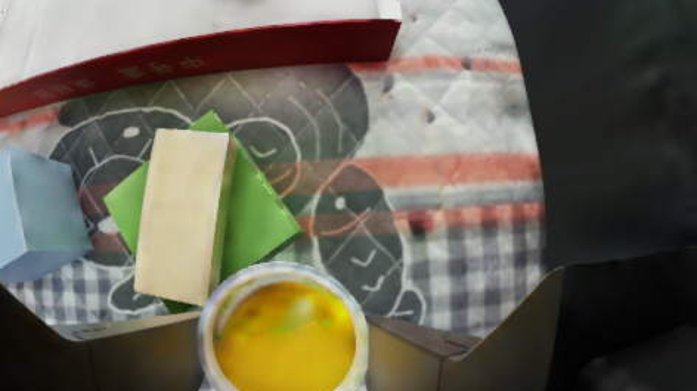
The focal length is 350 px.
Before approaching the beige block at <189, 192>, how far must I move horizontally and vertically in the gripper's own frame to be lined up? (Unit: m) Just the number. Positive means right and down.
-0.034, -0.040

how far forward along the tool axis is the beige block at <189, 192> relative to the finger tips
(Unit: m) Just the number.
0.024

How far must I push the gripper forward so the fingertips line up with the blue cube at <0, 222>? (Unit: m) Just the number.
0.037

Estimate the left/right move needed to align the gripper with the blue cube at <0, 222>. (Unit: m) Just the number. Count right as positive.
-0.155

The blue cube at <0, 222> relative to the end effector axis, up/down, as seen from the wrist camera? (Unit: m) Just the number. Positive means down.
-0.026

